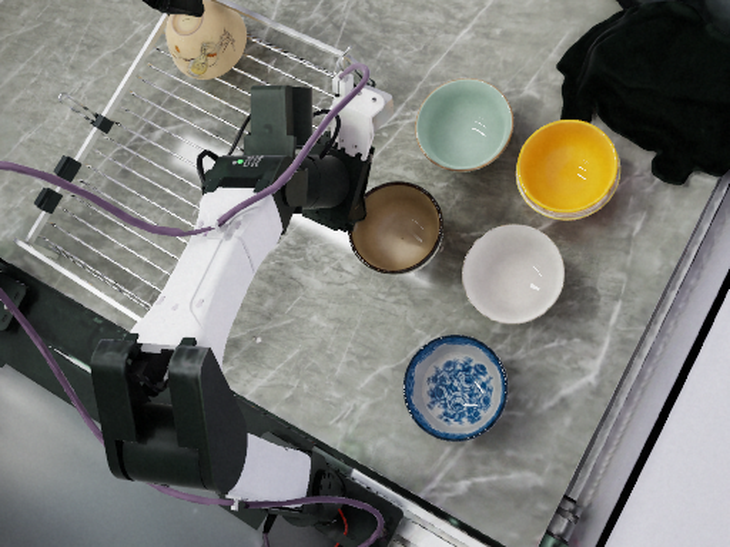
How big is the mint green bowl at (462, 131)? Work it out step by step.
Physical size ≈ 11.8 cm
Opposite edges: (415, 125), (512, 125)
Size in the image = 512 - 415 = 97 px
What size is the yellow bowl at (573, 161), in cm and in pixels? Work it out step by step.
Physical size ≈ 10.9 cm
Opposite edges: (533, 200), (603, 131)
Size in the image = √((603 - 533)² + (200 - 131)²) = 98 px
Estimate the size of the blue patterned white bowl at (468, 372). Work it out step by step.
Physical size ≈ 11.9 cm
Opposite edges: (456, 335), (456, 441)
Size in the image = 441 - 335 = 106 px
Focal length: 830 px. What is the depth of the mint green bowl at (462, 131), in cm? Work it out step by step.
Depth = focal length · physical size / size in the image = 830 · 11.8 / 97 = 101.0 cm
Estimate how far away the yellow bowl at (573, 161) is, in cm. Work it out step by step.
Depth = focal length · physical size / size in the image = 830 · 10.9 / 98 = 92.3 cm
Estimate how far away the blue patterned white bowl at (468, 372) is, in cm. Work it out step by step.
Depth = focal length · physical size / size in the image = 830 · 11.9 / 106 = 93.2 cm
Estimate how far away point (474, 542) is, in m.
0.956
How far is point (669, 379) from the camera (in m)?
0.968
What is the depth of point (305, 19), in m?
1.166
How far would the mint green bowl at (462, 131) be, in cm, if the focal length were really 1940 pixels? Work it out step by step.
Depth = focal length · physical size / size in the image = 1940 · 11.8 / 97 = 236.0 cm
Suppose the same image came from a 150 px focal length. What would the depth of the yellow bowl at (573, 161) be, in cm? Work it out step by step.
Depth = focal length · physical size / size in the image = 150 · 10.9 / 98 = 16.7 cm
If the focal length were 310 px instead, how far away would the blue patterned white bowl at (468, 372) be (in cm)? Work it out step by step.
Depth = focal length · physical size / size in the image = 310 · 11.9 / 106 = 34.8 cm
